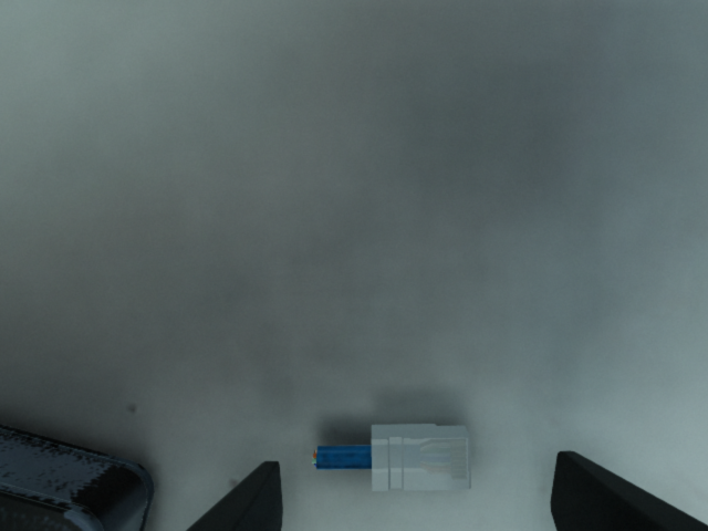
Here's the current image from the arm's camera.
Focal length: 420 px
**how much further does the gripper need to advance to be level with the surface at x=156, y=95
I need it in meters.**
Around 0.038 m.

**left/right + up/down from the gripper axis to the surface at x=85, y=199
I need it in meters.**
0.076 m to the left, then 0.052 m up.

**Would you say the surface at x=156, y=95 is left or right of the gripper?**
Left.

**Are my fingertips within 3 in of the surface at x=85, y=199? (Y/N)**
N.

